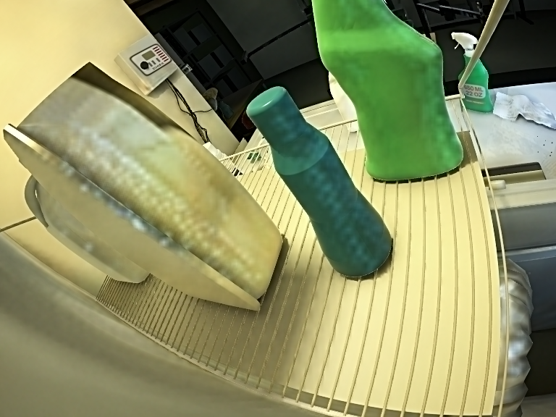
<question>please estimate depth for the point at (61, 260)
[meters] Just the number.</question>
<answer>0.589</answer>
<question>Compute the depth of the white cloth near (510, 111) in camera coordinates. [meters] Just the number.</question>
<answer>0.580</answer>
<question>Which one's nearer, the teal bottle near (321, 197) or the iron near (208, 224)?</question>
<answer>teal bottle</answer>
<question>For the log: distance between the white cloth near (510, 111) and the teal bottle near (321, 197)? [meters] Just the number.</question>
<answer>0.886</answer>
